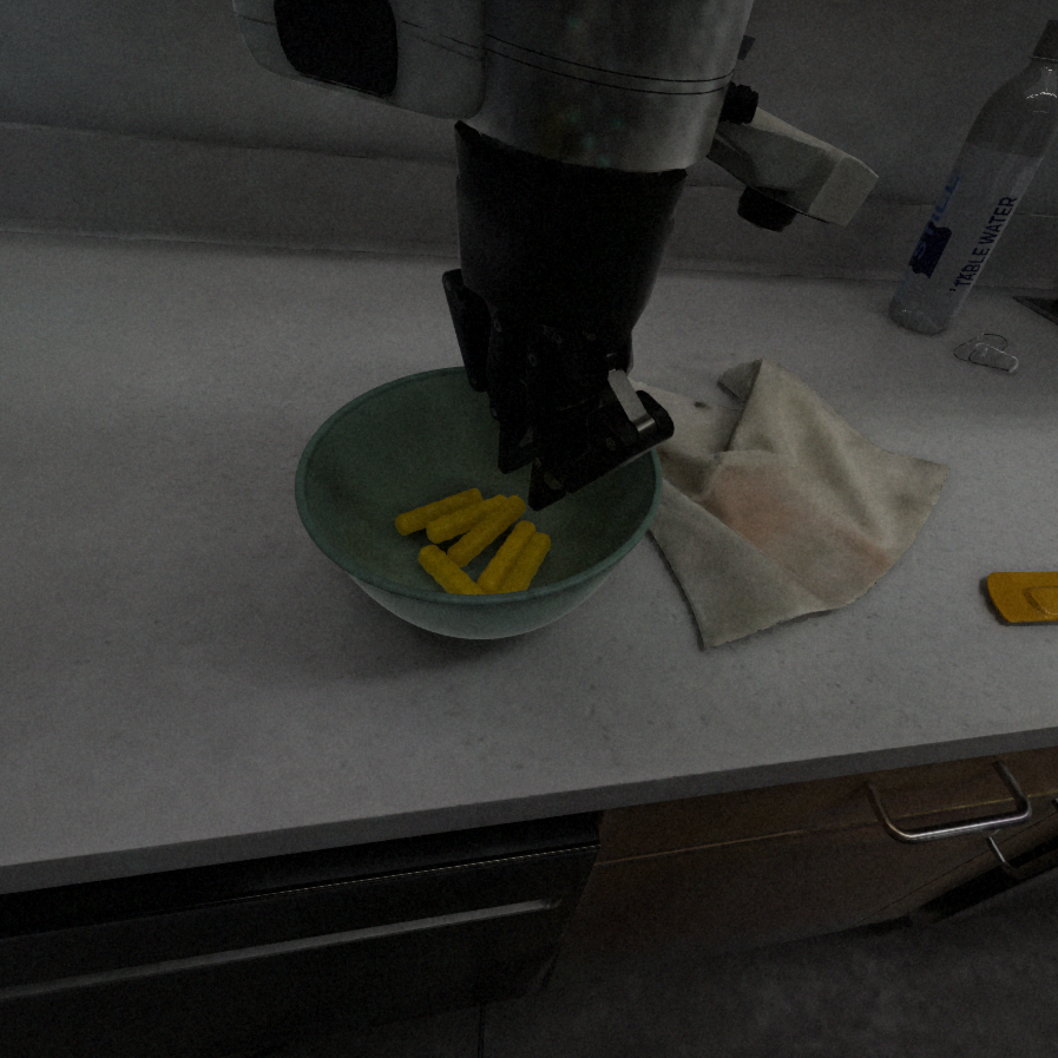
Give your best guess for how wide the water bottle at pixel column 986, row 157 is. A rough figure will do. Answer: 3 inches
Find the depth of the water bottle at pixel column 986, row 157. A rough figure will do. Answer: 21 inches
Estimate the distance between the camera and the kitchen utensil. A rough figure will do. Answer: 13 inches
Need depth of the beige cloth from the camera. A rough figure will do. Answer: 15 inches
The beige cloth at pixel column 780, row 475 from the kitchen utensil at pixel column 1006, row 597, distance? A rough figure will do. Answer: 6 inches
